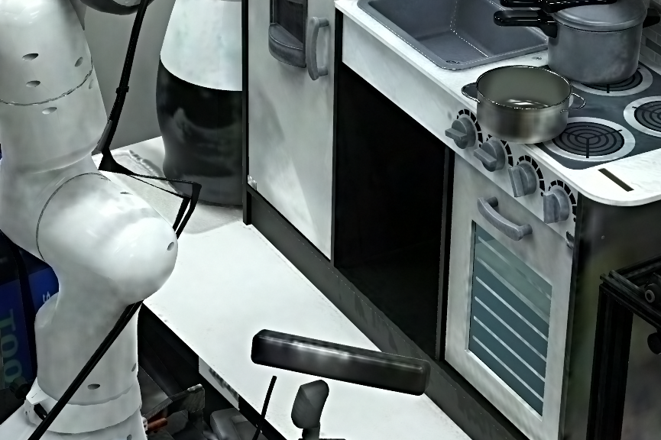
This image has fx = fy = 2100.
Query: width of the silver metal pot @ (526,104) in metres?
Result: Just about 0.13 m.
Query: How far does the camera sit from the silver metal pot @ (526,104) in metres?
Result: 2.68 m or so.
